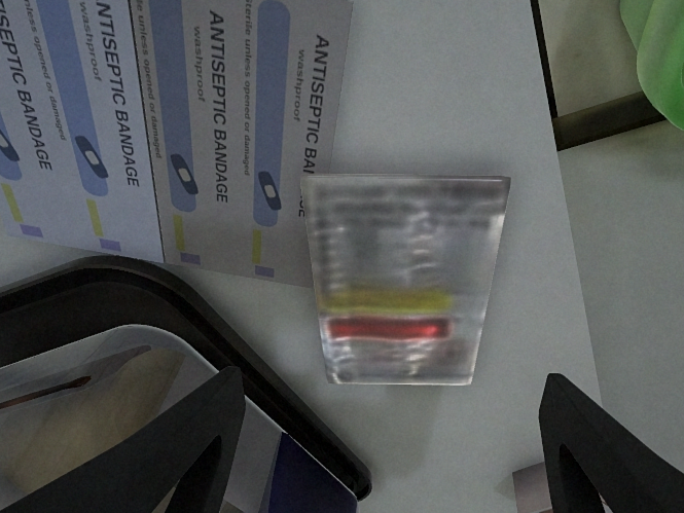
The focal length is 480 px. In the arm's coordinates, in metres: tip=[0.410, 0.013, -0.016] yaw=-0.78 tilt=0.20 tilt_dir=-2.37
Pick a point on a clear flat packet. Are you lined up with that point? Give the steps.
Clear flat packet: at (406, 253)
Going straight down, the gripper lands at: (398, 268)
Offset right in the image ≈ 0.002 m
Offset up in the image ≈ 0.006 m
Image right, in the arm's axes = (cos(yaw), sin(yaw)) = (cos(-0.78), sin(-0.78)) = (0.711, -0.703)
Image up, in the arm's axes = (-sin(yaw), cos(yaw)) = (0.703, 0.711)
Move = offset right × image right + offset up × image up = 0.002 × (0.711, -0.703) + 0.006 × (0.703, 0.711) = (0.006, 0.003) m
Target = tip + move = (0.410, 0.013) + (0.006, 0.003) = (0.416, 0.016) m
Distance to move = √(0.006² + 0.003²) = 0.007 m
Lined up (within 0.02 m)? 0.007 < 0.02, so yes
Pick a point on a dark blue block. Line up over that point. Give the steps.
Dark blue block: at (294, 479)
Going straight down, the gripper lands at: (398, 268)
Offset right in the image ≈ -0.040 m
Offset up in the image ≈ -0.107 m
Image right, in the arm's axes = (cos(yaw), sin(yaw)) = (cos(-0.78), sin(-0.78)) = (0.711, -0.703)
Image up, in the arm's axes = (-sin(yaw), cos(yaw)) = (0.703, 0.711)
Move = offset right × image right + offset up × image up = -0.040 × (0.711, -0.703) + (-0.107) × (0.703, 0.711) = (-0.104, -0.048) m
Target = tip + move = (0.410, 0.013) + (-0.104, -0.048) = (0.306, -0.035) m
Distance to move = √((-0.104)² + (-0.048)²) = 0.115 m
Already lined up (within 0.02 m)? 0.115 ≥ 0.02, so no
